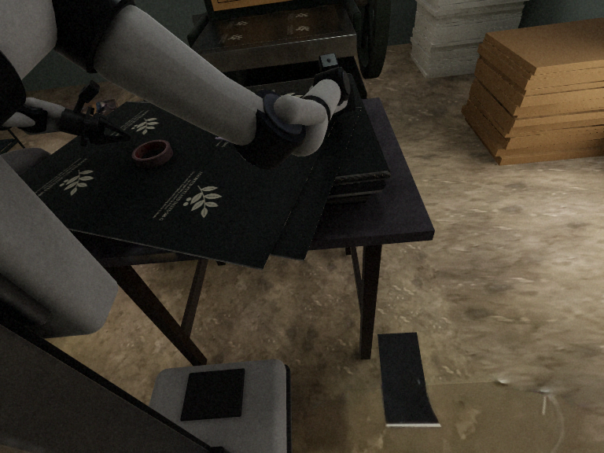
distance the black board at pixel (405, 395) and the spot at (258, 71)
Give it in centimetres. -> around 214.9 cm
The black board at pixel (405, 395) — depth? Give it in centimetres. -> around 118.2 cm
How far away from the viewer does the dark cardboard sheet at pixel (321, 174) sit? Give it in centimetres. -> around 70.5 cm
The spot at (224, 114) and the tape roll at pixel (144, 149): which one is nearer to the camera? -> the spot at (224, 114)
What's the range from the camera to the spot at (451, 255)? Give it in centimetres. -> around 159.3 cm
